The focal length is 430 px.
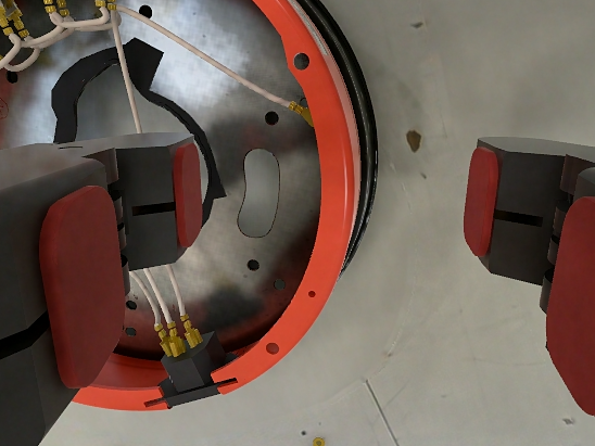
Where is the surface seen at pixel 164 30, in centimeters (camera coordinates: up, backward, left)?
(8.0, -17.7, 5.6)

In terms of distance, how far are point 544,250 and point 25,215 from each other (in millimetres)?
125

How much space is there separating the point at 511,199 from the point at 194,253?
5.96 inches

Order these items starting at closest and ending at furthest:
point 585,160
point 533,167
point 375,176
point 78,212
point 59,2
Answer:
point 78,212, point 585,160, point 533,167, point 59,2, point 375,176

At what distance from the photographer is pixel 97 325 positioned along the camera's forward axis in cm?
8.0

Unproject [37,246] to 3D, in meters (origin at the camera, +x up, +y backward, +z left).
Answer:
(-0.004, -0.065, 0.039)

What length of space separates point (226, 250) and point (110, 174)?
11.1 centimetres

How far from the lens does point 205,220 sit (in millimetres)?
212

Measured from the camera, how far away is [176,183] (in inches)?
5.26

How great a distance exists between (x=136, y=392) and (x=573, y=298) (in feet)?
0.607

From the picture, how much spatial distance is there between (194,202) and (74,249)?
82mm

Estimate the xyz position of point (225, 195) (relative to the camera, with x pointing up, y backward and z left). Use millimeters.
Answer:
(13, -207, 35)

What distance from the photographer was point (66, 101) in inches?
8.00

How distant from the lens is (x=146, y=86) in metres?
0.196

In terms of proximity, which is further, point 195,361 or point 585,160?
point 195,361

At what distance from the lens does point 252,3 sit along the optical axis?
18.2 cm

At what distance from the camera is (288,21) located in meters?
0.144

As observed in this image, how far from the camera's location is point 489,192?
0.128m

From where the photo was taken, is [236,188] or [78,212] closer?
[78,212]

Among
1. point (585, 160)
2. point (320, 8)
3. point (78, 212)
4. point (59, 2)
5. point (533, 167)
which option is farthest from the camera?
point (320, 8)

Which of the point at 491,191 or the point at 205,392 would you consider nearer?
the point at 491,191

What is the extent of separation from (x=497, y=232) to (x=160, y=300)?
14.5 cm

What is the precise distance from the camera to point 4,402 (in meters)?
0.061
